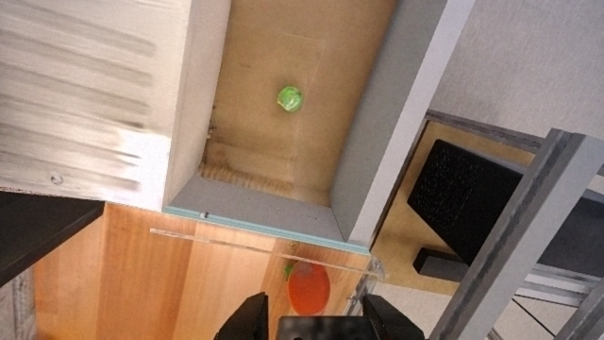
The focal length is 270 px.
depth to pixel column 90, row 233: 19.7cm
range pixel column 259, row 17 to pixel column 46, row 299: 29.7cm
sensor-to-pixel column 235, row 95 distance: 27.9cm
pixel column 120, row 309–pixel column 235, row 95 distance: 21.5cm
